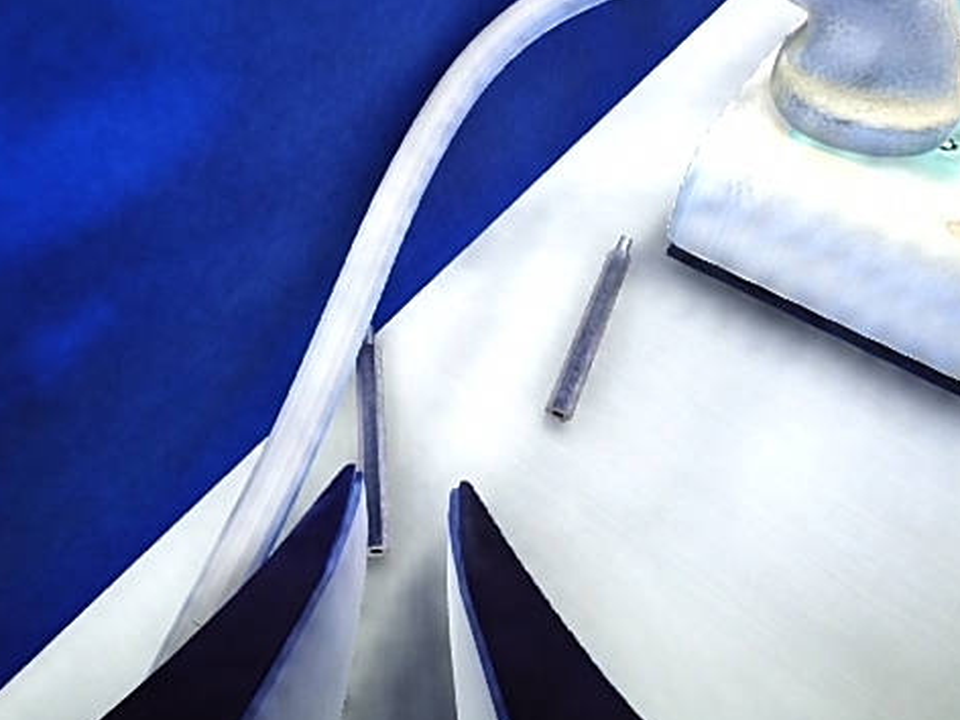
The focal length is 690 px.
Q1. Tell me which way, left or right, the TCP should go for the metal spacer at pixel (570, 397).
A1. Right.

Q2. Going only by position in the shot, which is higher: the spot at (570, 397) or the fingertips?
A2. The spot at (570, 397).

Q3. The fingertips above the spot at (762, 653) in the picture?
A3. Yes.

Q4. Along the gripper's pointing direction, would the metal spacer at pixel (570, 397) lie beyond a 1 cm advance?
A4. Yes.

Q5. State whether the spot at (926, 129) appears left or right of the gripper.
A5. Right.

